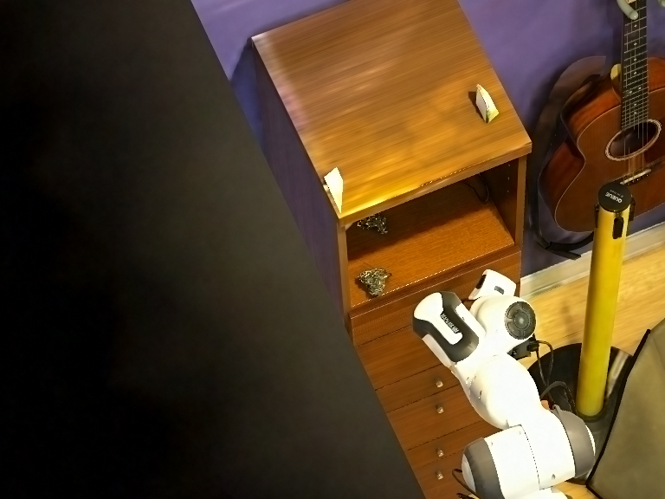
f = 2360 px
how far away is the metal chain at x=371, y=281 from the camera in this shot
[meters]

4.37 metres.

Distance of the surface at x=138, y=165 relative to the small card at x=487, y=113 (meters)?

1.37 metres.

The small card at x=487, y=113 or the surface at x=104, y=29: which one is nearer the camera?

The surface at x=104, y=29.

